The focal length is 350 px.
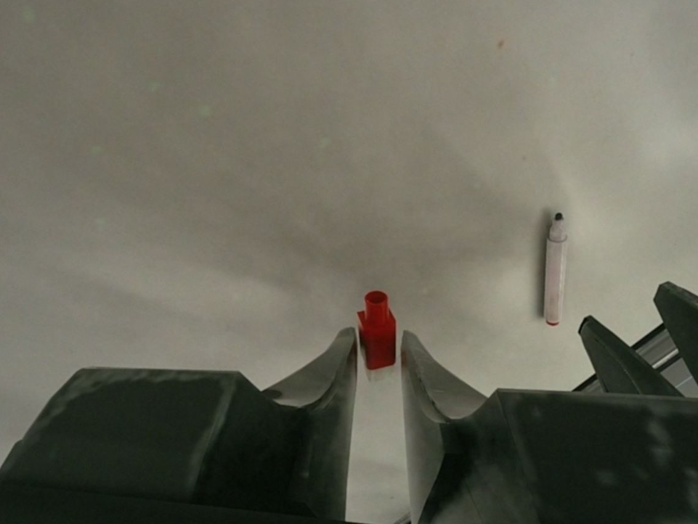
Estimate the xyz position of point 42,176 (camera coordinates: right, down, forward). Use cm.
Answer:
(-9.8, -2.7, 11.0)

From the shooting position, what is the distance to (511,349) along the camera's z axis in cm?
24.2

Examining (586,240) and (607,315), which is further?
(607,315)

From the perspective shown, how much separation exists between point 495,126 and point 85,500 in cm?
16.2

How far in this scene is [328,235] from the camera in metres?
0.151

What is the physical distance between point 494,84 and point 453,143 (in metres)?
0.025

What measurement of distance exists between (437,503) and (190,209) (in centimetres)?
11.9

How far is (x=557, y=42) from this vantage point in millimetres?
133

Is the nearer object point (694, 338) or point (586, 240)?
point (694, 338)

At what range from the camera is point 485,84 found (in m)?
0.134

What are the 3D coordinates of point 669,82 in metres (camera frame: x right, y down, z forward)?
(0.143, -0.080, 0.157)

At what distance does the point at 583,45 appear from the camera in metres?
0.137

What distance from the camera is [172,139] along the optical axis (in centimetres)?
11.4

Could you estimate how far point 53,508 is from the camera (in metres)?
0.027

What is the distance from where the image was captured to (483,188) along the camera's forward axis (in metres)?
0.160

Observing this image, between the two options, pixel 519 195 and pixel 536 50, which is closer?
pixel 536 50
